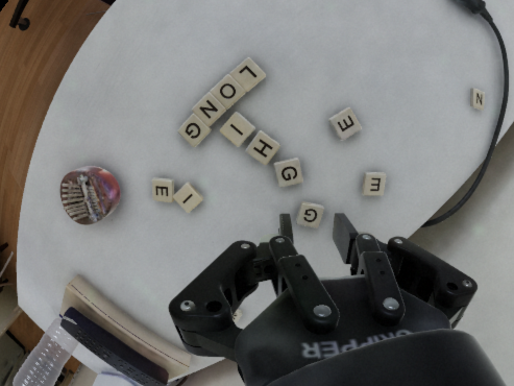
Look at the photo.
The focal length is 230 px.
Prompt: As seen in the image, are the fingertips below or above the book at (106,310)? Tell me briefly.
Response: The fingertips appear above the book at (106,310) in the image.

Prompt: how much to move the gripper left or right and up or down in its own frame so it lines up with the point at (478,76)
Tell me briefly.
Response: It's 17.5 cm right and 14.4 cm up.

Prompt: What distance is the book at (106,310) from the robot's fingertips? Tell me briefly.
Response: Looks like 26.5 cm.

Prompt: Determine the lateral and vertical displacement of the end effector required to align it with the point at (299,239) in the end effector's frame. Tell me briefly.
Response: Move 0.5 cm left and 2.4 cm down.

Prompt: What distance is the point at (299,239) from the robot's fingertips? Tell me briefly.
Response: Looks like 3.3 cm.

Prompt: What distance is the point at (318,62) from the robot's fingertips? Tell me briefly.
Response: Looks like 12.2 cm.

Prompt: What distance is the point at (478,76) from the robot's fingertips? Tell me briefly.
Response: Looks like 22.7 cm.

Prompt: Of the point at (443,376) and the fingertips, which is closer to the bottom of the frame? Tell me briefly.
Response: The point at (443,376) is closer to the bottom edge than the fingertips.

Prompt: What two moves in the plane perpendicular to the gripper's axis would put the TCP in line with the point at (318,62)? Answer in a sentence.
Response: It's 0.6 cm right and 12.1 cm up in the gripper's frame.

